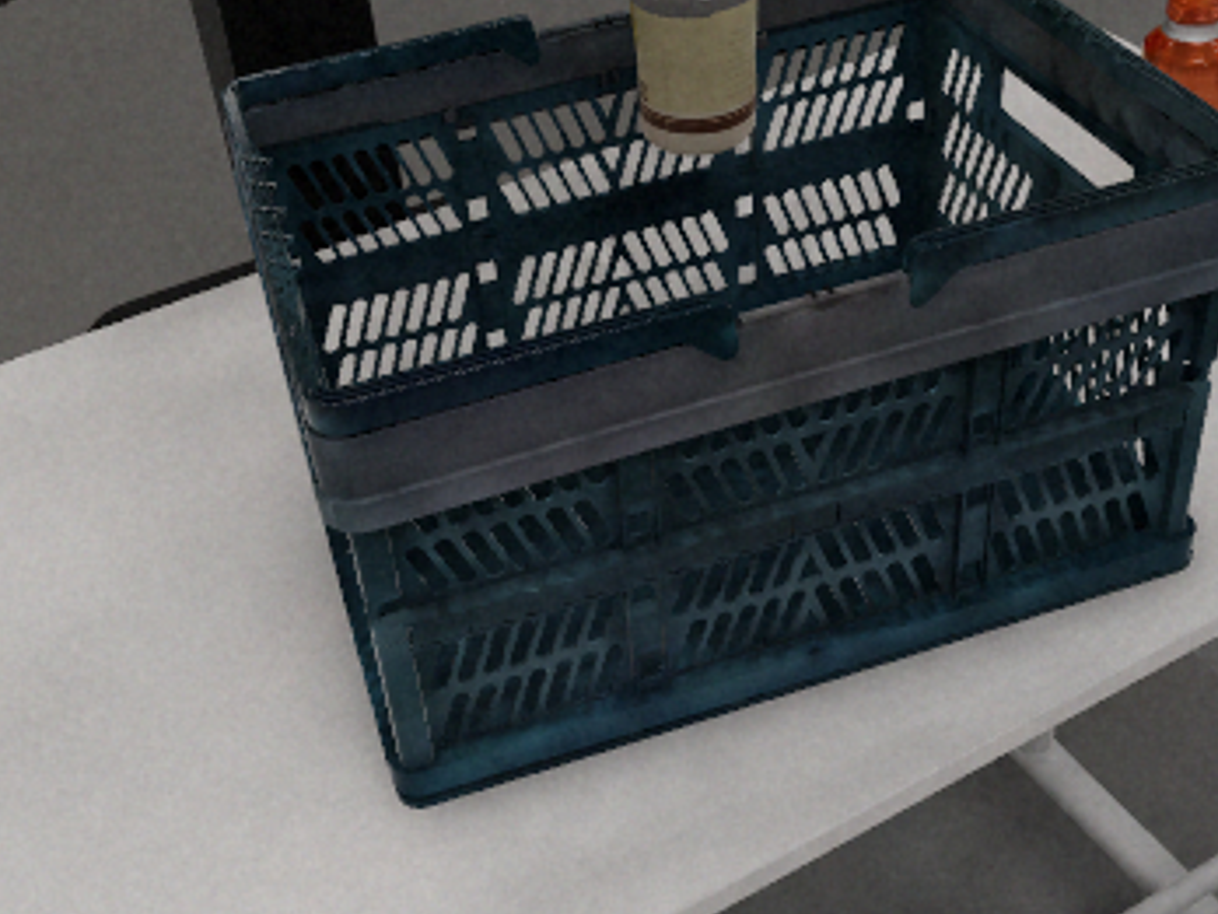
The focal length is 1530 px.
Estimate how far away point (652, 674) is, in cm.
77.9
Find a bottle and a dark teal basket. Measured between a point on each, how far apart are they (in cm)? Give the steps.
Bottle: at (708, 99), depth ≈ 75.8 cm
Dark teal basket: at (610, 485), depth ≈ 67.0 cm
Gap across the image ≈ 18.6 cm
Depth gap = 75.8 - 67.0 = 8.8 cm
Straight-line distance = √(gap across the image² + depth gap²) = √(18.6² + 8.8²) = 20.6 cm
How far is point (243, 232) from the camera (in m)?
2.592
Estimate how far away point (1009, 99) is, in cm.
122.4
